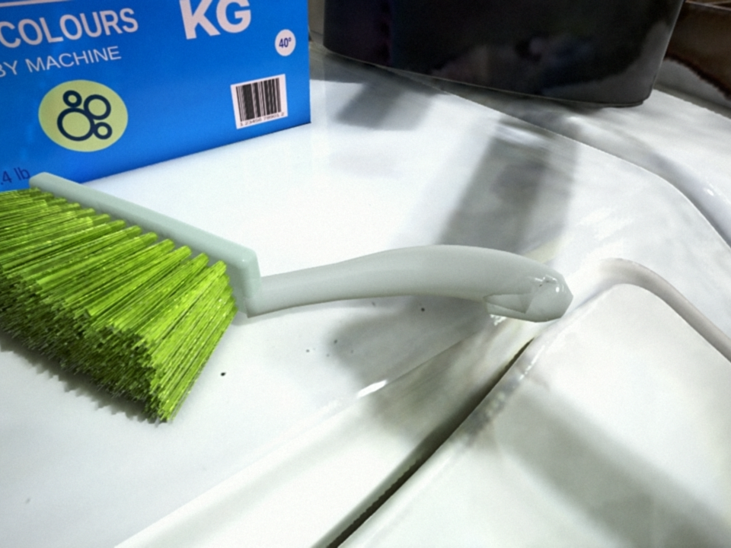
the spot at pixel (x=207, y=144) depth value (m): 0.278
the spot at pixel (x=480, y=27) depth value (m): 0.351
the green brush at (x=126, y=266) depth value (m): 0.142
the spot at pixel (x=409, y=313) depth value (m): 0.179
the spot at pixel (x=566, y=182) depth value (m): 0.268
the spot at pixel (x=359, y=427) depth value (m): 0.152
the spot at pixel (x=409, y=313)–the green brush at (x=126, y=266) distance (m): 0.107
